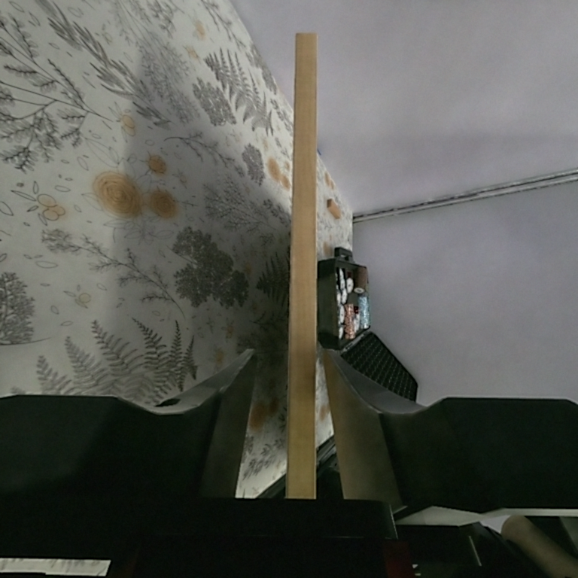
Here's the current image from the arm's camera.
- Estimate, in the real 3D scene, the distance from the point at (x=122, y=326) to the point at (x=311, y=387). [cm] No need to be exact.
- 17 centimetres
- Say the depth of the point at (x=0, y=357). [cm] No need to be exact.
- 15 centimetres
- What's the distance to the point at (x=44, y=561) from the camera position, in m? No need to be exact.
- 0.16 metres
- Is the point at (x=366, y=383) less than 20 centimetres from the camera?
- yes
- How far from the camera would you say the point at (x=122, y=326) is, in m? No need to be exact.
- 0.21 metres
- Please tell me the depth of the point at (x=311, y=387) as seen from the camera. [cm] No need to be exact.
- 14 centimetres
